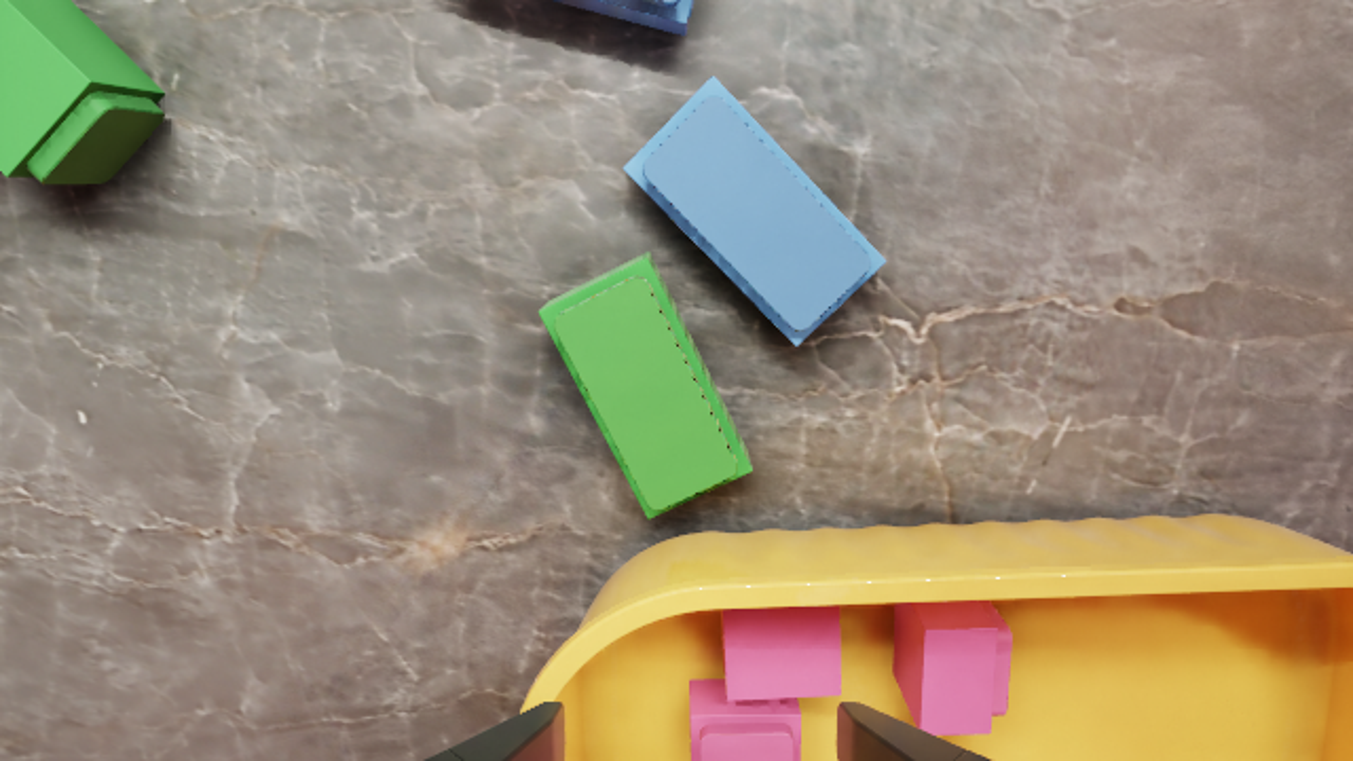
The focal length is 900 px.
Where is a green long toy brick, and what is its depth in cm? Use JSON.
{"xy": [669, 451], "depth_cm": 23.5}
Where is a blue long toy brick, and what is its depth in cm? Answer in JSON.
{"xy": [738, 195], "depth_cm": 22.0}
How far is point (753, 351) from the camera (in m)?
0.253
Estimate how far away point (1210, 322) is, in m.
0.252
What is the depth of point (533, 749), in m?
0.139
